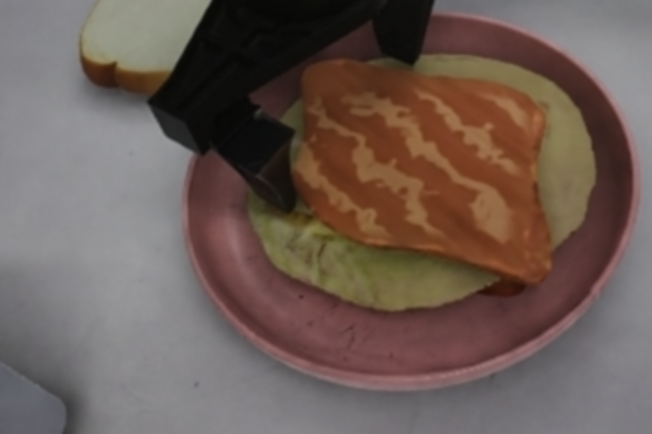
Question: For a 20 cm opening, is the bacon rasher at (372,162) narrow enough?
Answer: yes

